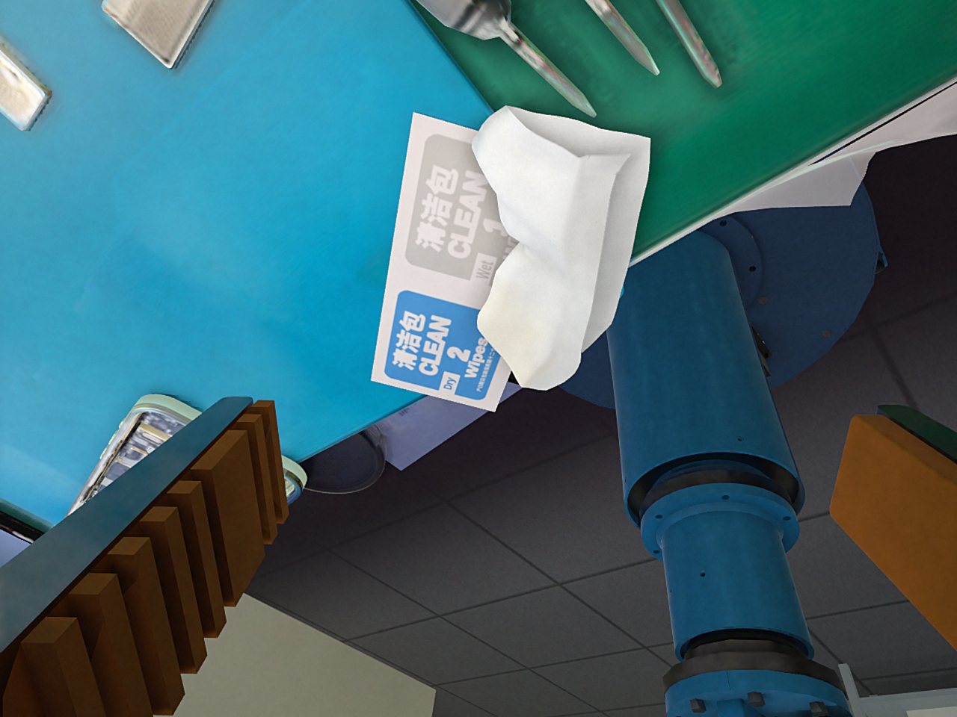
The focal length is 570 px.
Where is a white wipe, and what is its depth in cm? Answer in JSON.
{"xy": [591, 197], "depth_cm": 13.2}
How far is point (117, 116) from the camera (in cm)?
14.5
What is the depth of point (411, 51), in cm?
12.6
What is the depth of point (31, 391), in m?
0.228
